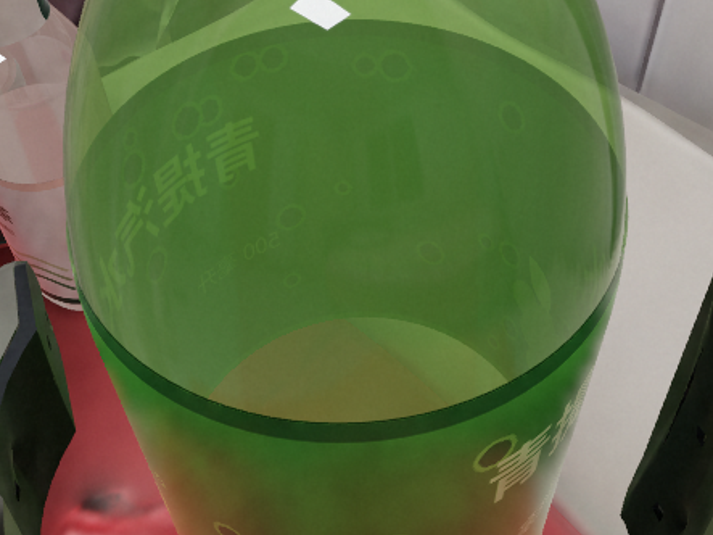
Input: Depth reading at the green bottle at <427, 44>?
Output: 6.4 cm.
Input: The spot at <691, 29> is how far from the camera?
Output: 52.8 cm.
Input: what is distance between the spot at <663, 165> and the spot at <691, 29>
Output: 10.4 cm.
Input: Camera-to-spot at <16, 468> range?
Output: 10.7 cm.
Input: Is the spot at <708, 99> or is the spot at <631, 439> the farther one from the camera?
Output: The spot at <708, 99>.
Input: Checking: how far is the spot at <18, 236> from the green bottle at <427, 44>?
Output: 36.4 cm.
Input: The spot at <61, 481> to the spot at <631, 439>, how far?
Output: 24.6 cm.
